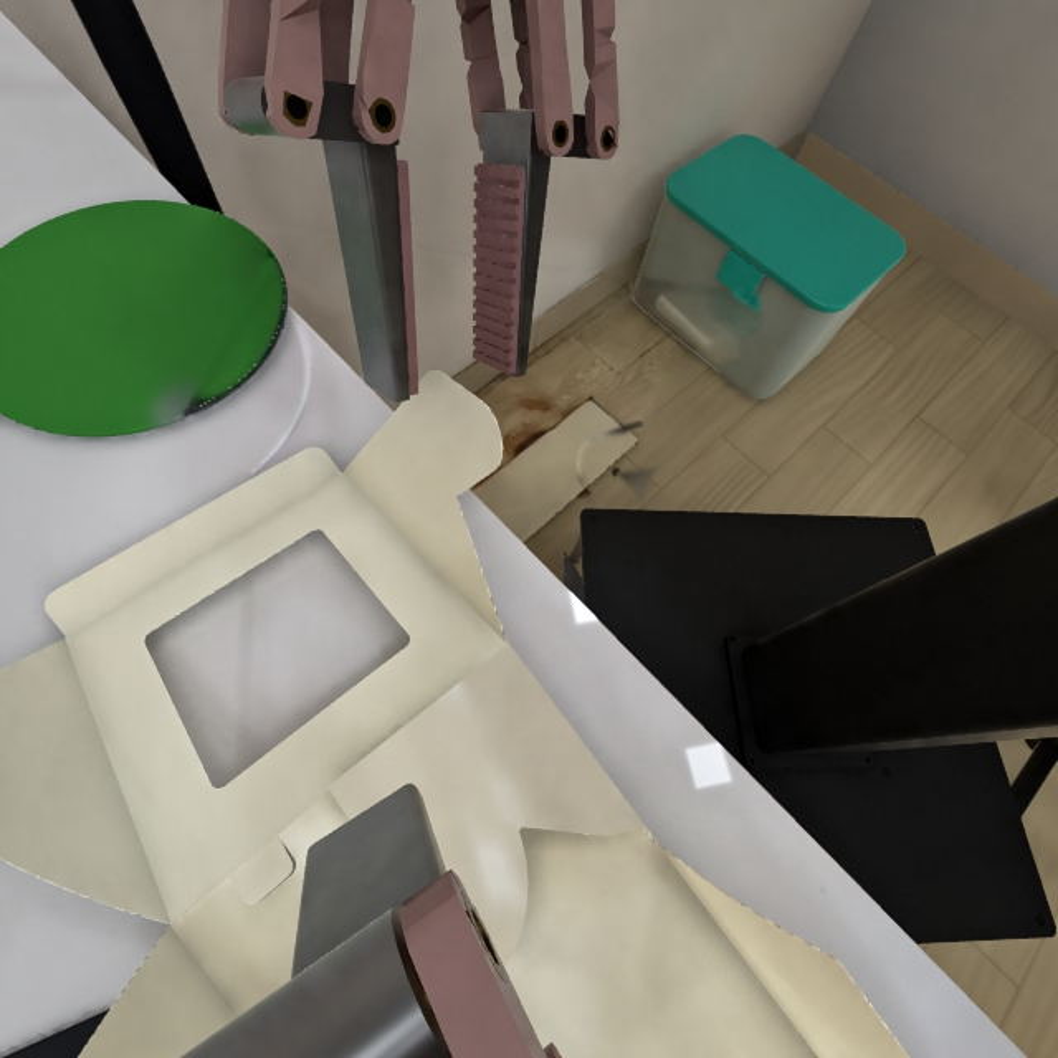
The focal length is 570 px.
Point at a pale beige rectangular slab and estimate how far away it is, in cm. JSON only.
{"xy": [589, 427], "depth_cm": 132.4}
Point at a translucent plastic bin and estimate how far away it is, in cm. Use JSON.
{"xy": [711, 275], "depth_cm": 127.1}
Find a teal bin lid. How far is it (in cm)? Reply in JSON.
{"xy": [853, 245], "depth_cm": 120.5}
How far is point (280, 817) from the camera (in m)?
0.178
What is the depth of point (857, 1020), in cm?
12.7
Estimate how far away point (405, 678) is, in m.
0.202
